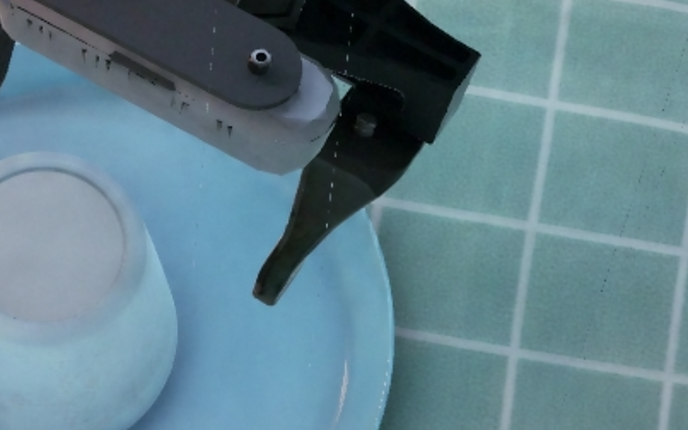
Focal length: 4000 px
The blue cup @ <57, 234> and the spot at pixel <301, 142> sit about 179 millimetres from each other.
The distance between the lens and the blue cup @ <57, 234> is 1098 millimetres.
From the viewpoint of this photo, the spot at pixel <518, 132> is 1207 millimetres away.
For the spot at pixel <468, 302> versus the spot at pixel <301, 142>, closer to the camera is the spot at pixel <301, 142>.
